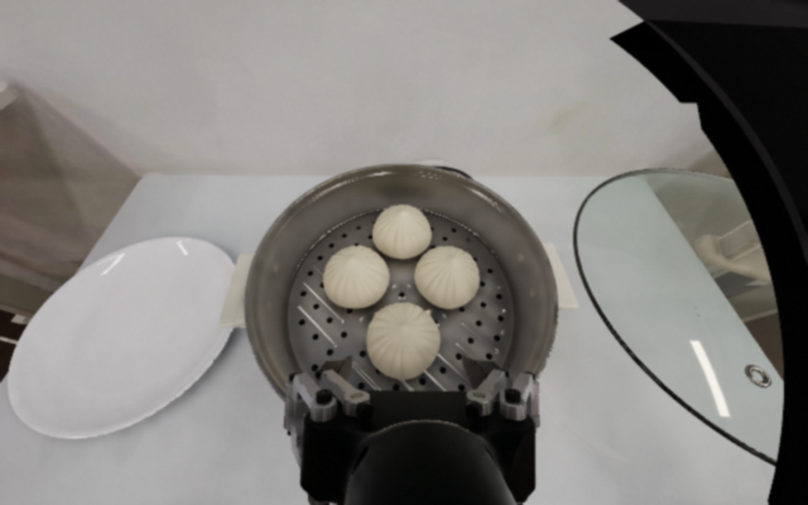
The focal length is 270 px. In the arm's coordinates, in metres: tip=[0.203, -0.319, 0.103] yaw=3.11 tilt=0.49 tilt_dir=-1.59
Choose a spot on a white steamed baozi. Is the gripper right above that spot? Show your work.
White steamed baozi: at (438, 270)
Where the gripper would land: (406, 365)
Error right in the picture ≈ 0.037 m
Error up in the picture ≈ 0.096 m
Picture right, in the arm's axes = (cos(yaw), sin(yaw)) = (cos(3.11), sin(3.11)) = (-1.000, 0.032)
Picture up, in the arm's axes = (-sin(yaw), cos(yaw)) = (-0.032, -1.000)
Move = error right * picture right + error up * picture up = 0.037 * (-1.000, 0.032) + 0.096 * (-0.032, -1.000) = (-0.040, -0.095) m
Goal = tip + move = (0.203, -0.319) + (-0.040, -0.095) = (0.163, -0.414) m
Length of the move = sqrt((-0.040)^2 + (-0.095)^2) = 0.103 m
Lined up (within 0.02 m)? 0.103 >= 0.02, so no
